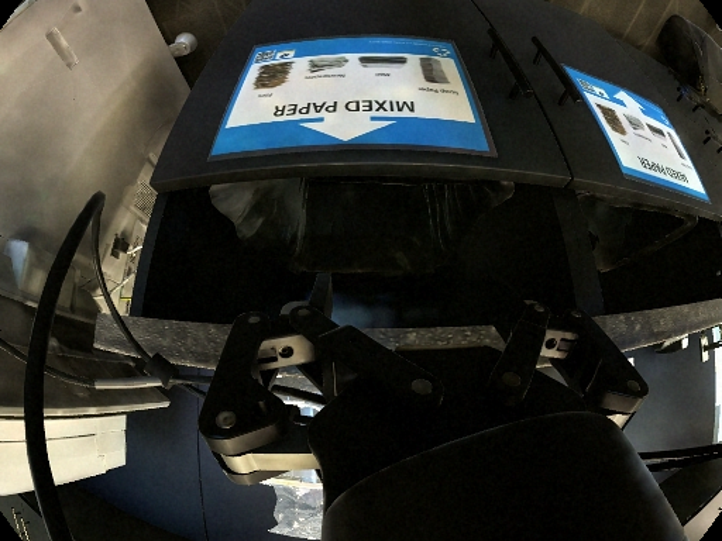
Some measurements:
The cabinet door at pixel (x=375, y=66): how much farther than the point at (x=526, y=379), in metres? Answer: 0.229 m
Give me the range from the camera to the point at (x=241, y=276). Give it in metres. Answer: 0.497 m
Give me the range from the camera to the point at (x=464, y=228). Give it in metres. Answer: 0.465 m
Could you tell me how far apart the point at (x=477, y=79) and the cabinet door at pixel (x=375, y=66) really are, in metres? Answer: 0.126 m
